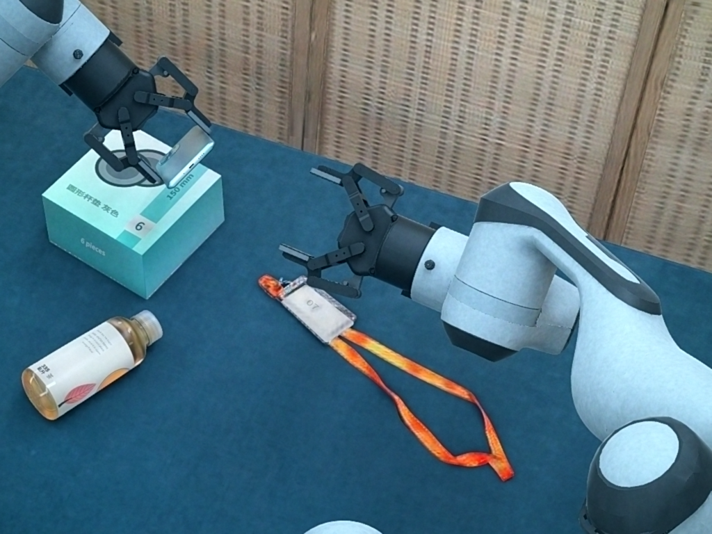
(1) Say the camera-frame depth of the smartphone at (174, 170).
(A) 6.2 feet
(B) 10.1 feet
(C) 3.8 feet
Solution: A
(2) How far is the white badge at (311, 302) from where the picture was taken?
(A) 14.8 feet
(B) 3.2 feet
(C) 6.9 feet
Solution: C
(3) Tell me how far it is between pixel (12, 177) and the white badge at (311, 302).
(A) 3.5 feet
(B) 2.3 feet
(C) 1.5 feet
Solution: C
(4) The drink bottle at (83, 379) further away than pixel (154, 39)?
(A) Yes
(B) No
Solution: B
